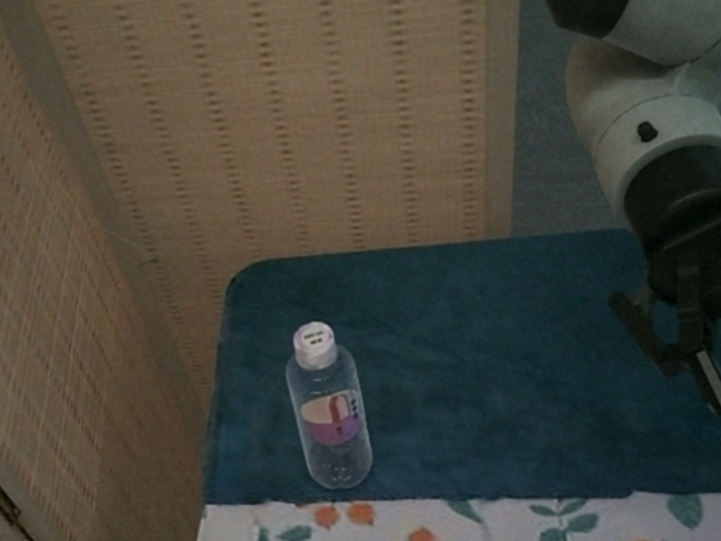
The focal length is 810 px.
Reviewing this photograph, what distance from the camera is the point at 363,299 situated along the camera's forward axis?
0.86 metres

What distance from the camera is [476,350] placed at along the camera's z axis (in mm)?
795

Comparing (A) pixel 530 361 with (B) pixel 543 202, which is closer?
(A) pixel 530 361

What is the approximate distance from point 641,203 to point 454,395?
0.29 metres

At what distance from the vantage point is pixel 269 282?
0.89 metres

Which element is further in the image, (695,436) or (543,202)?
(543,202)

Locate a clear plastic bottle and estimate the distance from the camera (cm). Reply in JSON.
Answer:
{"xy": [325, 414], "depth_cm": 61.4}

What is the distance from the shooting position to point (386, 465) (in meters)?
0.71

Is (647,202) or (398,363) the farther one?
(398,363)

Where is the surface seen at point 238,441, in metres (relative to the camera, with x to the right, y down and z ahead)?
(-0.114, 0.160, 0.743)

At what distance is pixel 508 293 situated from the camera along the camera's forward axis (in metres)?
0.84

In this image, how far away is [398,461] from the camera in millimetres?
712

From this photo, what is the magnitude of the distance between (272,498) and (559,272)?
384 mm

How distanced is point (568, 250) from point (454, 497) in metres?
0.33

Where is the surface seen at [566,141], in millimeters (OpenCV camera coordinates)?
(561, -351, 2258)

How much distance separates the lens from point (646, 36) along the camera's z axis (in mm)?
540

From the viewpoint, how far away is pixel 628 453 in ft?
2.29

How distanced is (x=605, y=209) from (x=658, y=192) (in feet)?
5.21
